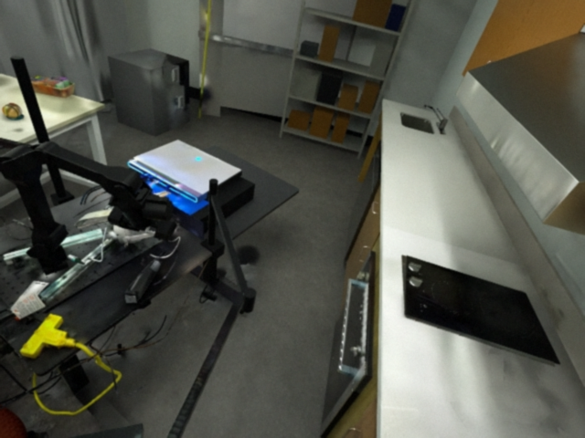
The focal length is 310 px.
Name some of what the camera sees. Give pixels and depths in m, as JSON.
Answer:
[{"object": "oven door", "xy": [341, 397], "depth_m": 1.167}, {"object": "yellow power splitter", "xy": [39, 341], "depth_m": 0.799}, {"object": "laptop", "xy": [189, 165], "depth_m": 1.383}]

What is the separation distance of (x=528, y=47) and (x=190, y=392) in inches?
59.70

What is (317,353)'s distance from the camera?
1.801 metres

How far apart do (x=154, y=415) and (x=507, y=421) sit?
138.3cm

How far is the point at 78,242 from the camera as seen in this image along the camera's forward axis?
1.080 metres

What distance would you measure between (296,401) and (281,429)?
0.469ft

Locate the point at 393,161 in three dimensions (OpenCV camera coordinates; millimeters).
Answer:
(611, -351, 1900)

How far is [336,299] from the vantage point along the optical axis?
6.976 feet

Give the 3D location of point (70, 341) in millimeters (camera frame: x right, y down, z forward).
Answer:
(-581, 322, 824)

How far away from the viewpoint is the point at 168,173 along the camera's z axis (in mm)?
1307

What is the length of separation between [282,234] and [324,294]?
0.630 metres

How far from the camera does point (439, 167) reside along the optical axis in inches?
76.90

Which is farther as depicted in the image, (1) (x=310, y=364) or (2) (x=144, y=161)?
(1) (x=310, y=364)

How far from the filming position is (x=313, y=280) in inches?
87.39

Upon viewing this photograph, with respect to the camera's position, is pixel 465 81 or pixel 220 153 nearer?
pixel 465 81

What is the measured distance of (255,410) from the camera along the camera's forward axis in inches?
59.72

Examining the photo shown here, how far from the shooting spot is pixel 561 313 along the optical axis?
1080 mm

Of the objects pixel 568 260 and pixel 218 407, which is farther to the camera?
pixel 218 407
